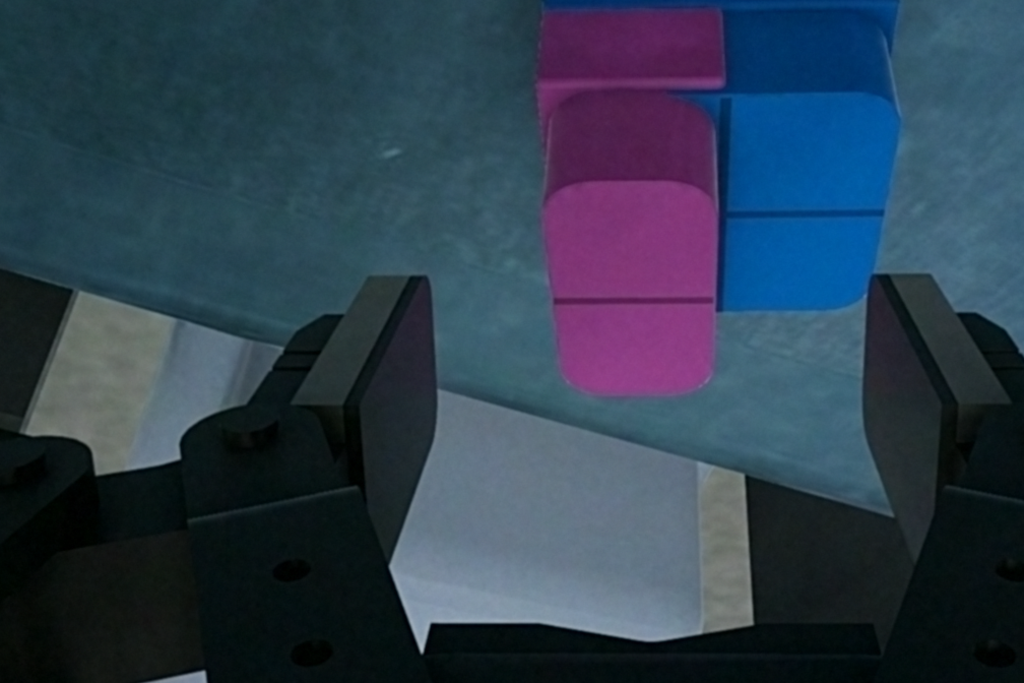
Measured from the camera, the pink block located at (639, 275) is 210 mm away.
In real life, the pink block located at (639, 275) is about 71 mm long.
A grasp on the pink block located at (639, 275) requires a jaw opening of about 27 mm.
